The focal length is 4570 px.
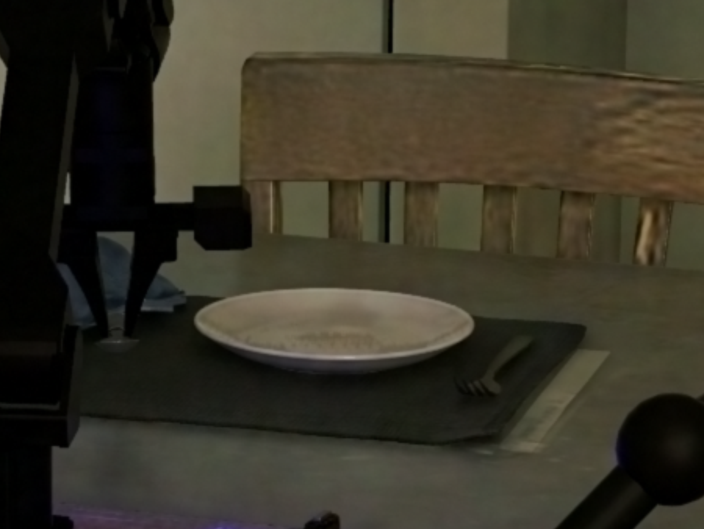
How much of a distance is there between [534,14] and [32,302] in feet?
7.625

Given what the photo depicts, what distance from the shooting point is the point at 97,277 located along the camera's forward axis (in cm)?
306.9

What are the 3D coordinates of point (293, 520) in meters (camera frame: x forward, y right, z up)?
(2.833, -0.036, -0.159)

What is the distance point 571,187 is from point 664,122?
89mm

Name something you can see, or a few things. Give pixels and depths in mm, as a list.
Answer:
- wooden chair (506, 138): 3605 mm
- white plate (293, 332): 3243 mm
- silver fork (479, 387): 3128 mm

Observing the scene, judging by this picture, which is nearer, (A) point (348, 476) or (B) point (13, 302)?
(B) point (13, 302)

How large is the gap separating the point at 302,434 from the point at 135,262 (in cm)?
16.5

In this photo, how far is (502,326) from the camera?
129.57 inches

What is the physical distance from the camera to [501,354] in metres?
3.187

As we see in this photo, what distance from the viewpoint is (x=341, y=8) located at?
4840 millimetres

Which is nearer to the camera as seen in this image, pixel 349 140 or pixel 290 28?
pixel 349 140

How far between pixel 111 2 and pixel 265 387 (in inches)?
17.91

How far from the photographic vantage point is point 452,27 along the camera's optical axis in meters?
4.807

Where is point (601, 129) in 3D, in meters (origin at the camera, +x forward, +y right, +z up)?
(3.586, 0.196, 0.106)

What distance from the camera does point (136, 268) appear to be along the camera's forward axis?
10.055ft

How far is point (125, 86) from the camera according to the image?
3.021 metres

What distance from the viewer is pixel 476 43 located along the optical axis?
480.3 centimetres

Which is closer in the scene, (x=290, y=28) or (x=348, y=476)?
(x=348, y=476)
